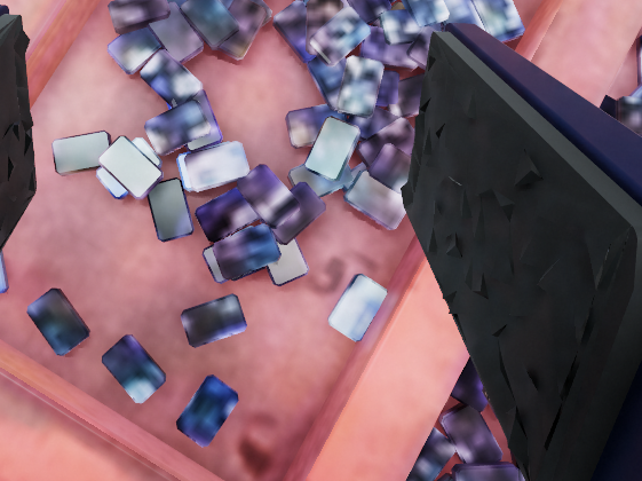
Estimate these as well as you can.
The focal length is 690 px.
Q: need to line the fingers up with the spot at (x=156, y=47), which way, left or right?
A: left
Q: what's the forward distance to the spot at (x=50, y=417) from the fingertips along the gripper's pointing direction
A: 1.8 cm
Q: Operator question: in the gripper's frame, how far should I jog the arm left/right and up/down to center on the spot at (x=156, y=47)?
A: left by 1.7 cm and down by 1.0 cm
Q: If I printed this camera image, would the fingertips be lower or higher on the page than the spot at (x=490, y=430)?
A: higher
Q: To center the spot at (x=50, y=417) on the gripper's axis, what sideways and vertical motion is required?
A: left by 3.5 cm and down by 7.3 cm
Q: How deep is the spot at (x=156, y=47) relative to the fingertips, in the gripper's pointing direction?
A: 7.0 cm
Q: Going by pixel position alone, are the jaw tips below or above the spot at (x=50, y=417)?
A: above
